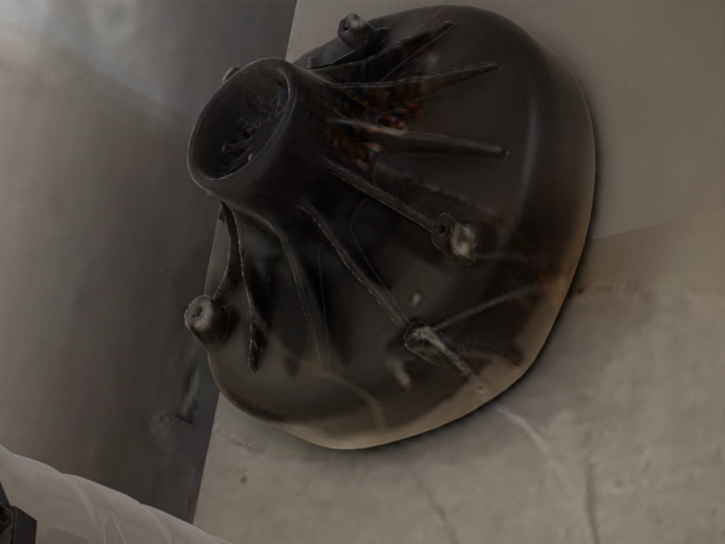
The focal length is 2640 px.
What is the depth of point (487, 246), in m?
0.554
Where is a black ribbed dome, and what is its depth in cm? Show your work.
Position in the image: (402, 251)
Opposite edges: (216, 224), (587, 229)
Apparent size = √((587 − 216)² + (229 − 224)²) = 371 px
Real size ≈ 8.4 cm
Distance = focal length × real size / apparent size = 2640 × 8.4 / 371 = 59.8 cm
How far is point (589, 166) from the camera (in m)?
0.572
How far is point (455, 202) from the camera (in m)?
0.561
